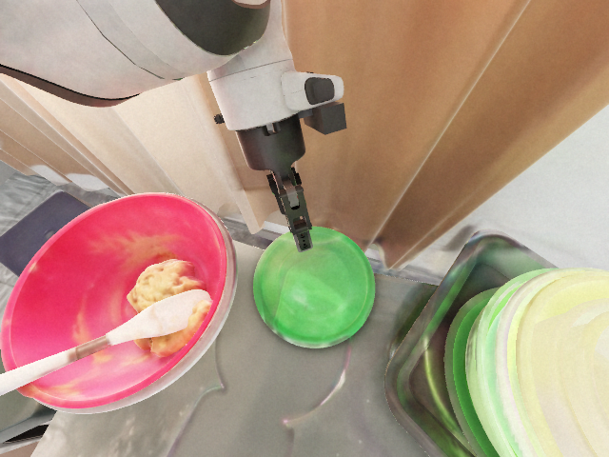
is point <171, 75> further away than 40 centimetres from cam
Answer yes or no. no
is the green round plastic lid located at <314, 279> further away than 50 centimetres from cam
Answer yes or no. no
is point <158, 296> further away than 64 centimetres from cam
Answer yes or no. no
